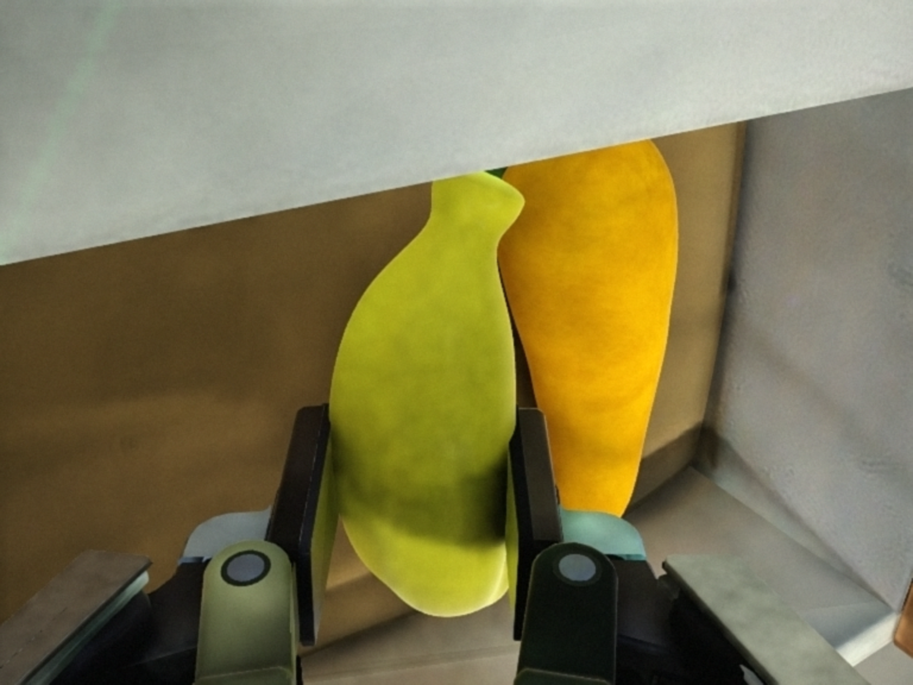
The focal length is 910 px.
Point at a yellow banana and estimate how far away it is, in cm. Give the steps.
Location: (445, 540)
Edges: (415, 608), (429, 217)
Size in the image = √((429 - 415)² + (608 - 217)²) = 391 px
Physical size ≈ 7.1 cm
Depth = focal length · physical size / size in the image = 910 · 7.1 / 391 = 16.5 cm
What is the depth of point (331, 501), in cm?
16.0
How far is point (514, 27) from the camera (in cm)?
8.3
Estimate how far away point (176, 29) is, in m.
0.07
